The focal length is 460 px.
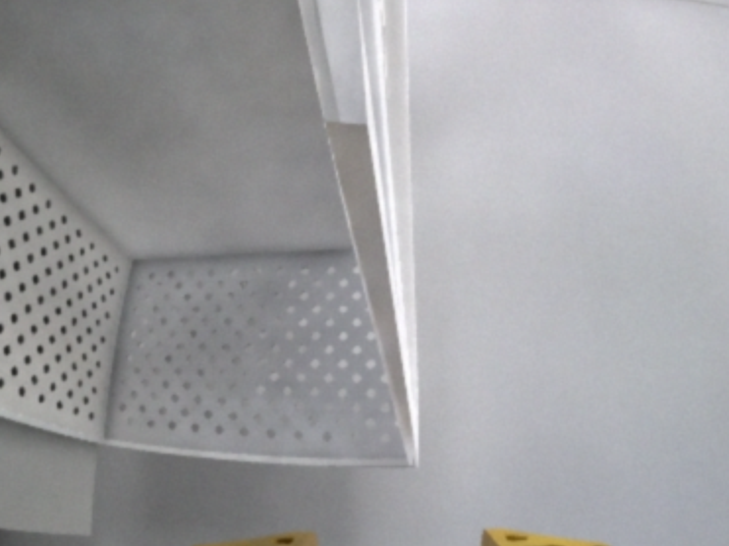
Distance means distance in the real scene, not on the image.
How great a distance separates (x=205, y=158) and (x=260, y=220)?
3.67 inches

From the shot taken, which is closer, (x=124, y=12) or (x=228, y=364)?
(x=124, y=12)

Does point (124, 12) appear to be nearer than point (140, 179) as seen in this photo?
Yes

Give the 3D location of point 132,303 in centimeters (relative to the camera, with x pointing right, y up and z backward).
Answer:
(-25.3, -3.3, -46.3)

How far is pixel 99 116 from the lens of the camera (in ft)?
0.898

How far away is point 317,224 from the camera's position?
0.404 metres

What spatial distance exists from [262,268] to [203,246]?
0.216 ft

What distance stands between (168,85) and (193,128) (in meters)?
0.042

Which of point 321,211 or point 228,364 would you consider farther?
point 228,364

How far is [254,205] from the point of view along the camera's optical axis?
14.85 inches

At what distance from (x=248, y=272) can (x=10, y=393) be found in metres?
0.253

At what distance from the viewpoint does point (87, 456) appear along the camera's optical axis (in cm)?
38.3

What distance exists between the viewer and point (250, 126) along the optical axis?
28.9cm

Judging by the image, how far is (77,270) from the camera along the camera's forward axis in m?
0.385

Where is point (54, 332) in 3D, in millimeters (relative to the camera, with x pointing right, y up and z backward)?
(-276, -52, -347)

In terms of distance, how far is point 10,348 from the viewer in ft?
0.956

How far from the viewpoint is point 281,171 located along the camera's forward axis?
0.334 meters
